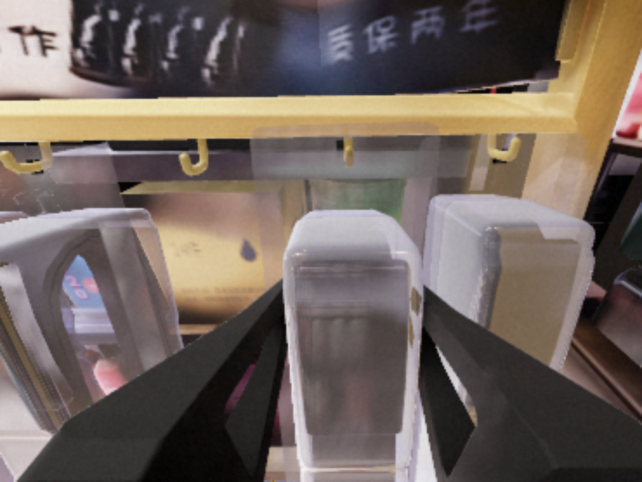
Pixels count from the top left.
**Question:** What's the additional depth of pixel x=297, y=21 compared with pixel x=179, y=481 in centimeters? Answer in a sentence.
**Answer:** Behind pixel x=179, y=481, at a greater camera distance, sits pixel x=297, y=21, by 12 cm.

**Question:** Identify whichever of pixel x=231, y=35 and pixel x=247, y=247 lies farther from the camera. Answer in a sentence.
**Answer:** Looking at pixel x=231, y=35 and pixel x=247, y=247, the one further back is pixel x=247, y=247.

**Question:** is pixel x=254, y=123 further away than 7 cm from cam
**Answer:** yes

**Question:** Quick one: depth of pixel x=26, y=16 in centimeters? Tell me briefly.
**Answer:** The depth at pixel x=26, y=16 is 17 cm.

